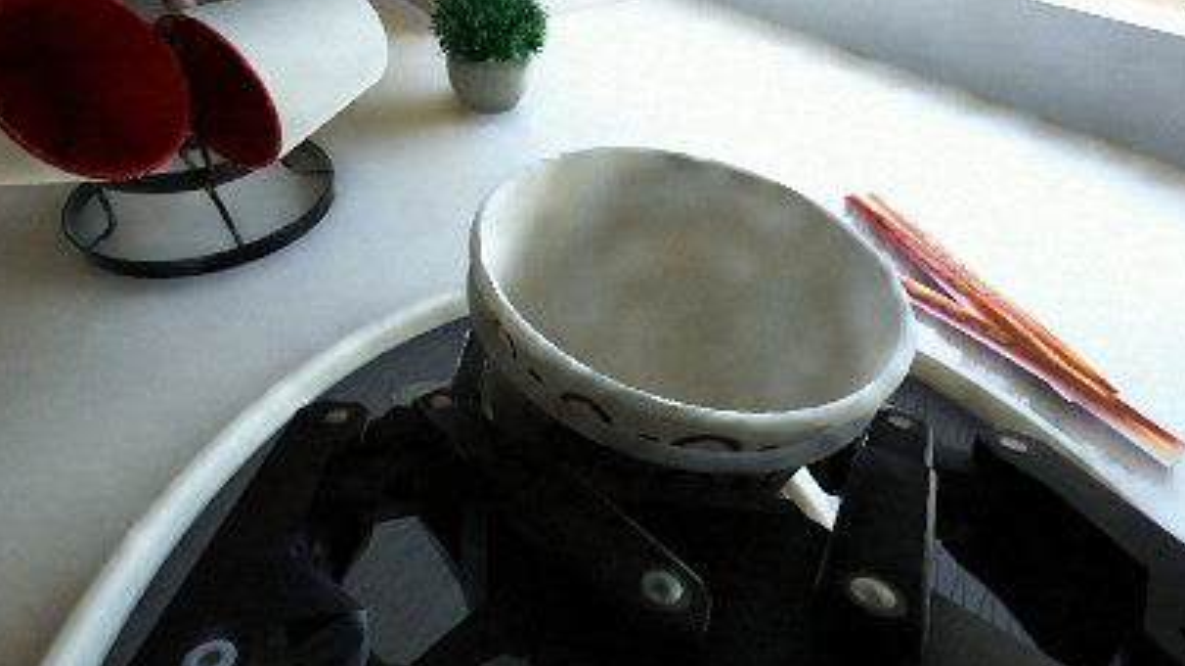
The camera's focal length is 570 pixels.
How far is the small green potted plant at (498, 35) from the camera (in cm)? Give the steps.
Actual span ≈ 10.7 cm
Edges: (446, 62), (545, 13)
Span in the image = √((545 − 446)² + (62 − 13)²) = 110 px
Depth = focal length × actual span ÷ span in the image = 570 × 10.7 ÷ 110 = 55.4 cm
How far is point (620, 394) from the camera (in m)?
0.083
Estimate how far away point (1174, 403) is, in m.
0.345
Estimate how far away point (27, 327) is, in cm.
35.2
